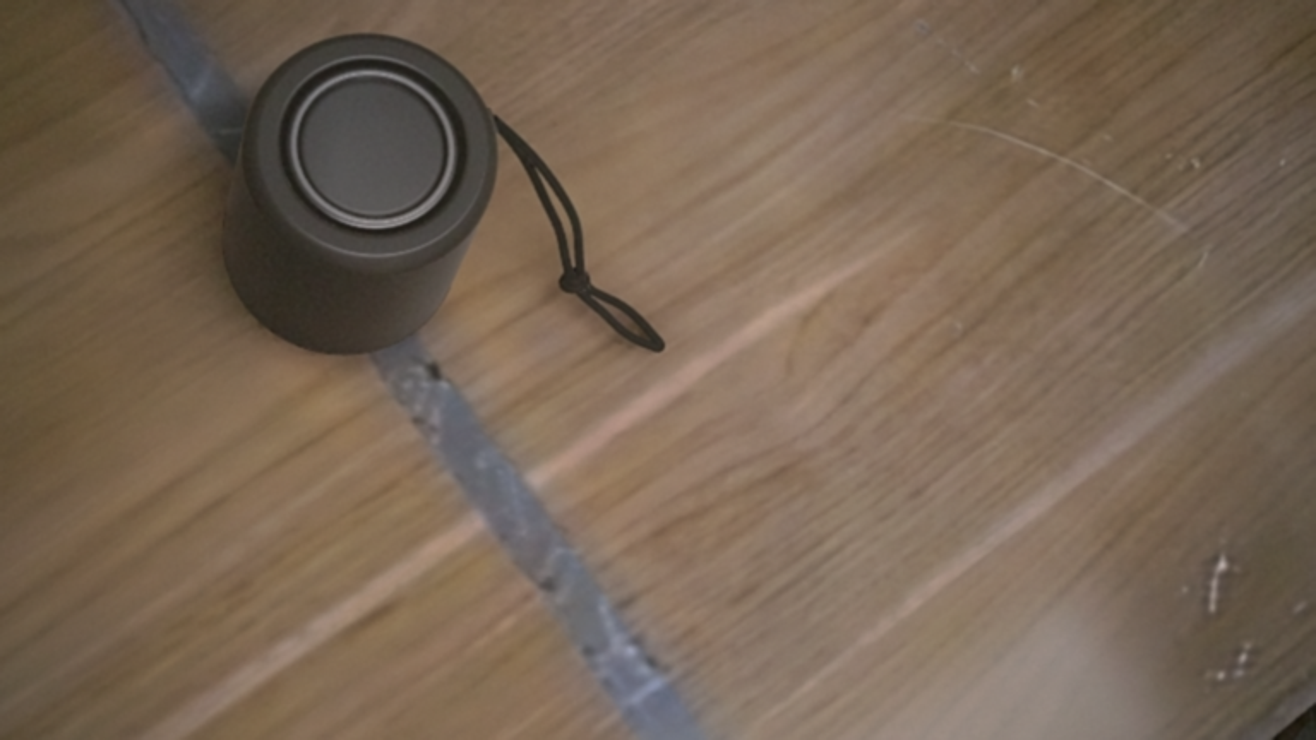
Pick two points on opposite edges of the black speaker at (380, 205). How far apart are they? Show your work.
Physical size ≈ 7.7 cm
Opposite edges: (241, 141), (469, 246)
Size in the image = sqrt((469 - 241)^2 + (246 - 141)^2) = 251 px
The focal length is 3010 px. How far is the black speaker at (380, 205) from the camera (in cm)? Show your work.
Depth = focal length * physical size / size in the image = 3010 * 7.7 / 251 = 92.3 cm
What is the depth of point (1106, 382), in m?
1.06
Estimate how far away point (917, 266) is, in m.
1.06
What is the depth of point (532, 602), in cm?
100.0
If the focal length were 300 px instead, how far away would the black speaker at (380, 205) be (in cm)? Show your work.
Depth = focal length * physical size / size in the image = 300 * 7.7 / 251 = 9.2 cm
